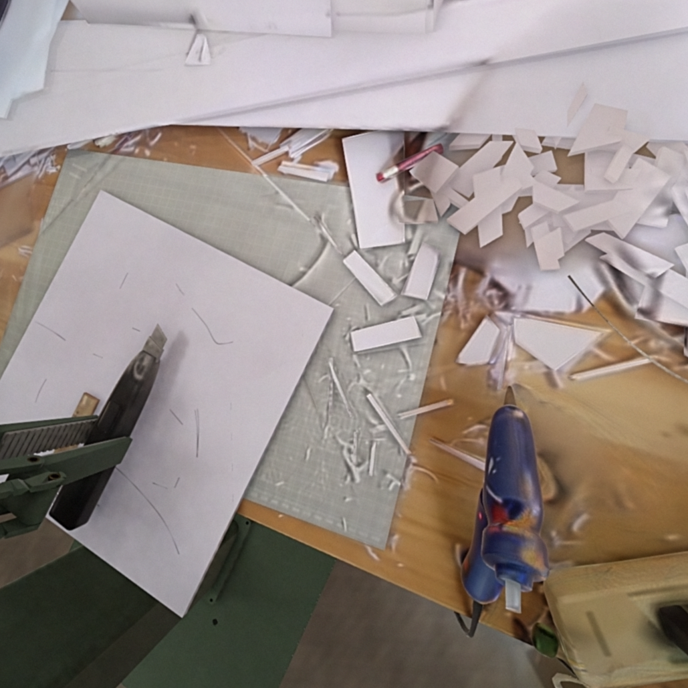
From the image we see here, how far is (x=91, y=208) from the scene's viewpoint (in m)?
0.36

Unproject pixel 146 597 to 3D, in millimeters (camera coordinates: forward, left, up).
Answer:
(470, 264, -338)

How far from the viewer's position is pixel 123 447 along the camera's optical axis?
0.29m

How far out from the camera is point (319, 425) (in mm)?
285

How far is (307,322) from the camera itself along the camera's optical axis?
0.949ft

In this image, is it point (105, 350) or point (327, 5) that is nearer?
point (327, 5)

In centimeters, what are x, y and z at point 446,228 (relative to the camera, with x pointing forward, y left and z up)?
(27.2, -9.0, 10.1)

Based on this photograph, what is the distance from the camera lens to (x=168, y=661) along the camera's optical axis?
0.71 metres

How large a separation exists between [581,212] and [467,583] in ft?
0.93

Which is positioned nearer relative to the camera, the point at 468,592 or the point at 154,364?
the point at 468,592

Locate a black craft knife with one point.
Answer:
(122,416)

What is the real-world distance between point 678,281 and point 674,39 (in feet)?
0.63

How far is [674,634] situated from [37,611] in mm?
594

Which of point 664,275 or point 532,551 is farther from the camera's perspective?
point 664,275

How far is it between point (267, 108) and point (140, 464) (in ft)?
1.17

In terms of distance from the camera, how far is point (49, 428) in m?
0.26

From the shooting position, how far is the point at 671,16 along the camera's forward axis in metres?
0.23

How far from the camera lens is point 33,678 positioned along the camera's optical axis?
1.150 feet
